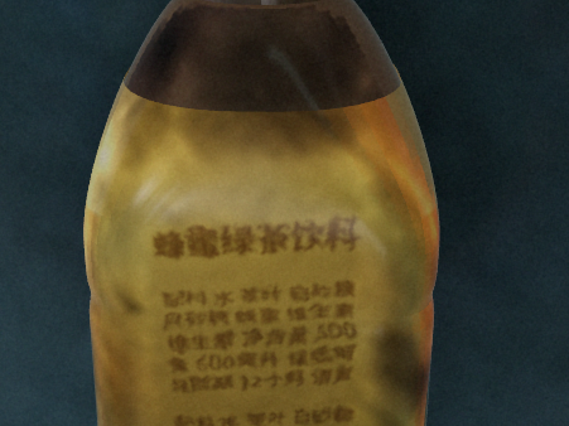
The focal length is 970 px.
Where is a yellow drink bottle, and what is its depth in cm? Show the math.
Pixel: (323, 202)
Opposite edges: (87, 198), (436, 198)
Size in the image = 436 - 87 = 349 px
Actual size: about 5.6 cm
Distance = focal length * actual size / size in the image = 970 * 5.6 / 349 = 15.6 cm
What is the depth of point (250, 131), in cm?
14.8
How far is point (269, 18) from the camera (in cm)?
15.1
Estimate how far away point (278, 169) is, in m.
0.148
